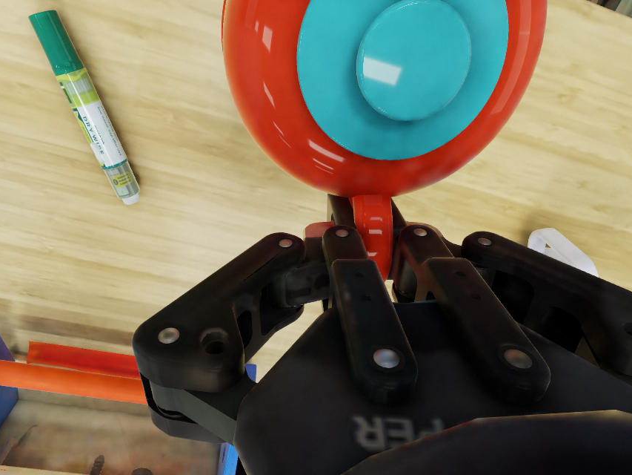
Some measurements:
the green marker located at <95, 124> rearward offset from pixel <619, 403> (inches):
7.5
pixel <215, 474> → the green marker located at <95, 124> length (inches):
13.7
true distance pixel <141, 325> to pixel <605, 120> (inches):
14.3
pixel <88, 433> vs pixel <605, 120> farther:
pixel <88, 433>
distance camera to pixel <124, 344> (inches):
15.7
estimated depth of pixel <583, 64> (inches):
11.7
